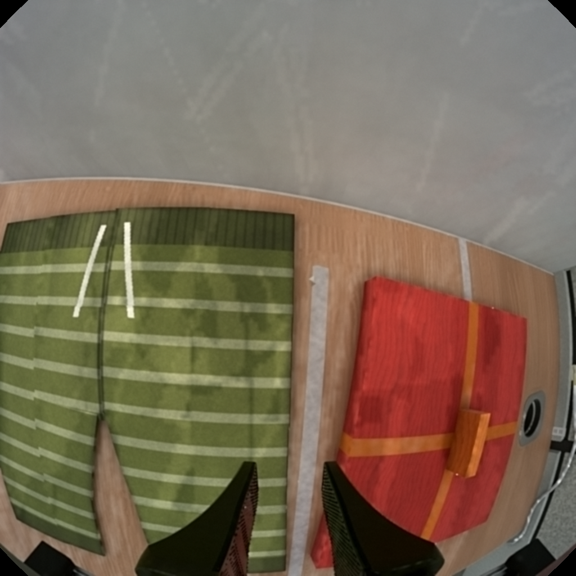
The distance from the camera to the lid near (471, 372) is 189 mm.
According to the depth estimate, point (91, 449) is 136 mm from the camera.
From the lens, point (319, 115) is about 126 mm away.
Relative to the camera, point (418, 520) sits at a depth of 153 mm.
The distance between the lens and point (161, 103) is 115 mm.
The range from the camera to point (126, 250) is 171 mm.
